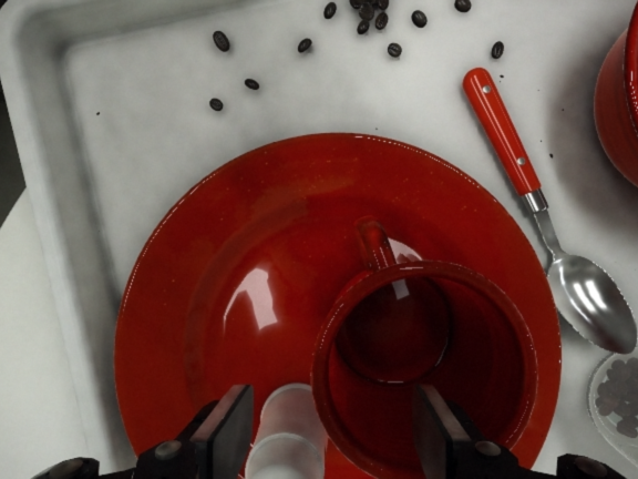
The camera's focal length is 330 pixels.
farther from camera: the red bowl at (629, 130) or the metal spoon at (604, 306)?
The metal spoon.
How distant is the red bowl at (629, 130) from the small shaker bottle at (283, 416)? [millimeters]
243 millimeters.
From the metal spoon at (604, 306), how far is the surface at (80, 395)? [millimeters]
314 millimeters.
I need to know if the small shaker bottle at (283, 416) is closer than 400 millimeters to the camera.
Yes.
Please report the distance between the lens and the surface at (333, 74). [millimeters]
215 millimeters.
